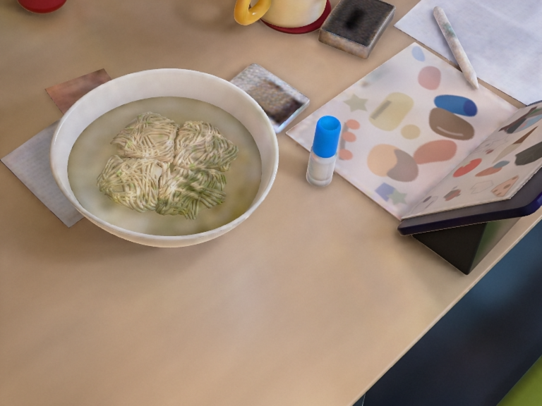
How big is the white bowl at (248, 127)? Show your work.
Actual size ≈ 20.8 cm
Edge pixels: (49, 157), (278, 157)
Size in the image = 278 - 49 = 229 px
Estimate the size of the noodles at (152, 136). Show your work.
Actual size ≈ 5.3 cm
Edge pixels: (120, 131), (174, 141)
Size in the image = √((174 - 120)² + (141 - 131)²) = 55 px
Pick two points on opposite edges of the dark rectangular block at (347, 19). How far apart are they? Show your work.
Actual size ≈ 6.8 cm
Edge pixels: (329, 12), (382, 33)
Size in the image = √((382 - 329)² + (33 - 12)²) = 57 px
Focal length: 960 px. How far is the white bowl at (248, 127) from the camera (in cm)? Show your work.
Depth = focal length × actual size / size in the image = 960 × 20.8 / 229 = 87.2 cm
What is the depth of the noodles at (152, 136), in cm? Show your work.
Depth = focal length × actual size / size in the image = 960 × 5.3 / 55 = 92.5 cm
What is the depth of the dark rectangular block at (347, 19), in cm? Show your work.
Depth = focal length × actual size / size in the image = 960 × 6.8 / 57 = 114.5 cm
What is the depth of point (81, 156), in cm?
89.6
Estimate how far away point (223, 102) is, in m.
0.945
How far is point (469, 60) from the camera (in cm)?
113.3
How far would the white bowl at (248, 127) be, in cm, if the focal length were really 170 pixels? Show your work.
Depth = focal length × actual size / size in the image = 170 × 20.8 / 229 = 15.4 cm
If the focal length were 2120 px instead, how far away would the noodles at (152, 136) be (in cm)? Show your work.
Depth = focal length × actual size / size in the image = 2120 × 5.3 / 55 = 204.3 cm
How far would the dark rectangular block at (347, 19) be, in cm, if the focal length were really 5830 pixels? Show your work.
Depth = focal length × actual size / size in the image = 5830 × 6.8 / 57 = 695.5 cm
